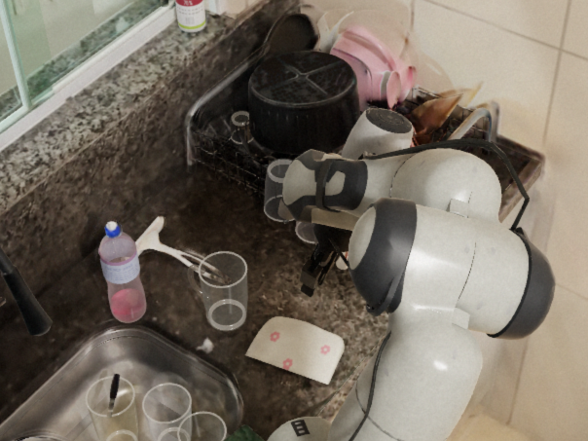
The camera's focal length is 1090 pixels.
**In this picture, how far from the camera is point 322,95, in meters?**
About 1.98 metres.

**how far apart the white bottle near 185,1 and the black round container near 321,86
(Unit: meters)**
About 0.29 metres.

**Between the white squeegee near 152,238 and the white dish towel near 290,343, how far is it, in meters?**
About 0.35 metres.

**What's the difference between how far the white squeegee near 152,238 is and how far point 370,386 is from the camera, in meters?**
About 0.92 metres.

